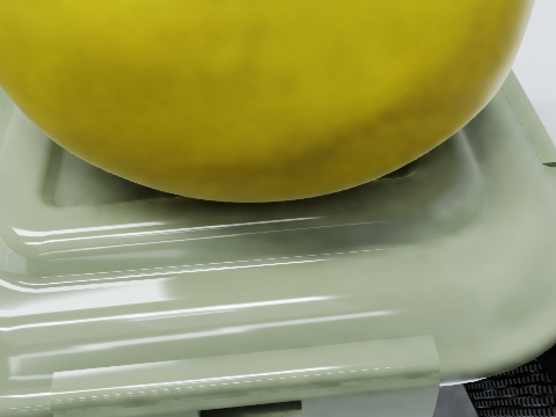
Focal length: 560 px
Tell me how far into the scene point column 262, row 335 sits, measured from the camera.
2.7 inches
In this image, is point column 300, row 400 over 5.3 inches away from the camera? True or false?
false
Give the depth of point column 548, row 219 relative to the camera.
3.0 inches
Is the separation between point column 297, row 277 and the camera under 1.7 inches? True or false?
false
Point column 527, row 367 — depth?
3.5 inches
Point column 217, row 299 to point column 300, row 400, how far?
0.6 inches
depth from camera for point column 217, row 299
2.7 inches
